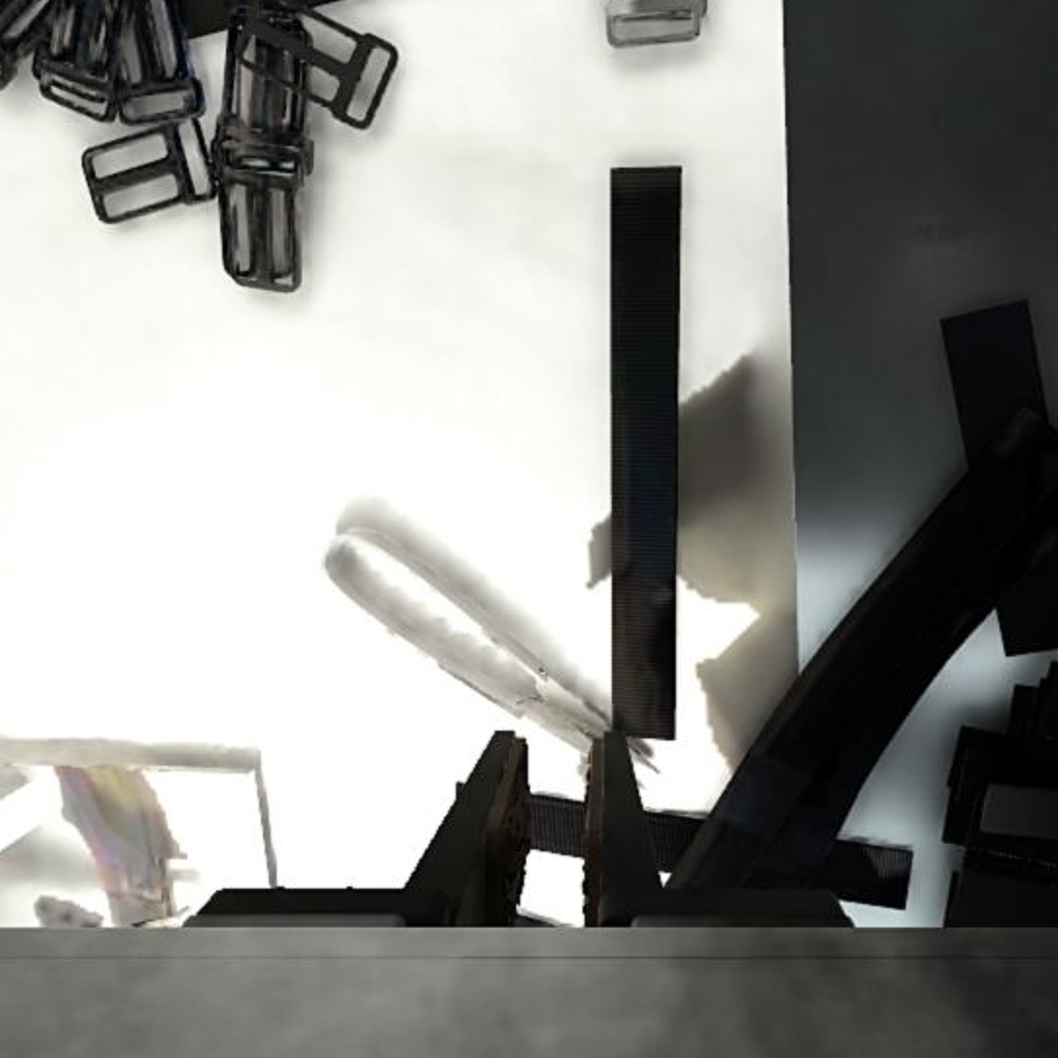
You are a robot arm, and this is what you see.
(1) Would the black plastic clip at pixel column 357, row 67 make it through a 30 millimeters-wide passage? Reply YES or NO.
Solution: YES
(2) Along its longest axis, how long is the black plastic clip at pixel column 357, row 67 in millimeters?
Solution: It's about 35 millimeters long.
